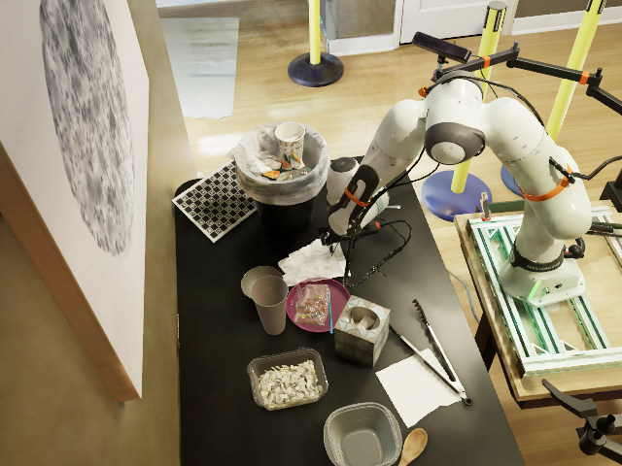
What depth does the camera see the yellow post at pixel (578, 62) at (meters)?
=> 2.55
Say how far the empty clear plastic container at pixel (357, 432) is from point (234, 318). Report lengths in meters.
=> 0.47
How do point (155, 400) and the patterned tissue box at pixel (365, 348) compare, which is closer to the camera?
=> point (155, 400)
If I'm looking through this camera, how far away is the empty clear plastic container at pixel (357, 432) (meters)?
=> 1.48
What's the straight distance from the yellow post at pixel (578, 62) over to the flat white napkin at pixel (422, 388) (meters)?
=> 1.73
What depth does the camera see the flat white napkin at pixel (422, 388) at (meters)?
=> 1.55
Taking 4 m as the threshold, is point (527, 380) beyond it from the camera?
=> Nope
